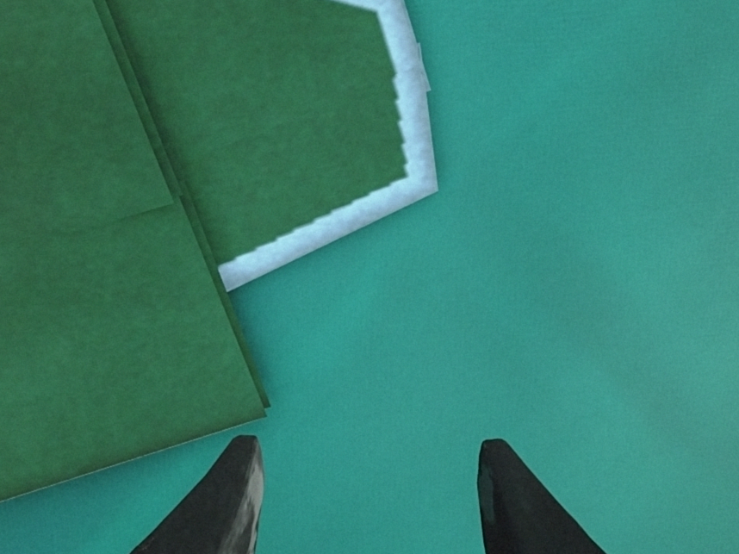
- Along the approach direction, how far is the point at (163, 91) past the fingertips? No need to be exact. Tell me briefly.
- Roughly 10 cm ahead of the tips.
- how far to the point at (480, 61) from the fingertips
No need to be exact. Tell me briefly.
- About 12 cm.
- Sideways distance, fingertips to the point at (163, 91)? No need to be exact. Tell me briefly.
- Just about 5 cm left.
